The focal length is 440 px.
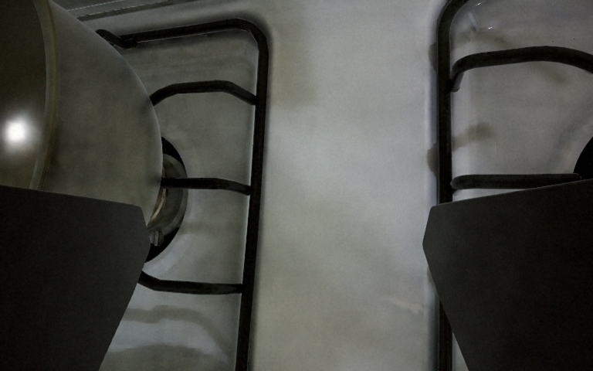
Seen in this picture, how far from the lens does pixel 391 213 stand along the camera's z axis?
234 mm

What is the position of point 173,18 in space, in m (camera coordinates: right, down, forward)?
(-0.086, -0.117, 0.310)

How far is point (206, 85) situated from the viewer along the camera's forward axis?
255mm

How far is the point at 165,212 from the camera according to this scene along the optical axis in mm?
318

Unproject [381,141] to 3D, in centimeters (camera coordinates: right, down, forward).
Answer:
(4.7, -2.4, 24.3)

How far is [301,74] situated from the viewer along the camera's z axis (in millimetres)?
267

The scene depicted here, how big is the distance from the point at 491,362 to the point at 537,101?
0.214 m

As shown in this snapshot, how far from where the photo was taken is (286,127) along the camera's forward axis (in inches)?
10.42

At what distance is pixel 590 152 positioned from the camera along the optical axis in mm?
276

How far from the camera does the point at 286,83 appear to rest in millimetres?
270

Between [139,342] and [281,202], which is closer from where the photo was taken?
[281,202]

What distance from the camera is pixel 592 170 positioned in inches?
10.80

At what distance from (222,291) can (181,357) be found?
3.30 inches

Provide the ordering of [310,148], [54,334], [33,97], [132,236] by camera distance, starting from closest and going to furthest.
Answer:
[54,334] → [132,236] → [310,148] → [33,97]

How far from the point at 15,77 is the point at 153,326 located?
0.596 feet

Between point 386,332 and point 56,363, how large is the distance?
18.8cm

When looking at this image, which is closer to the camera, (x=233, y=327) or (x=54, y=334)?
(x=54, y=334)
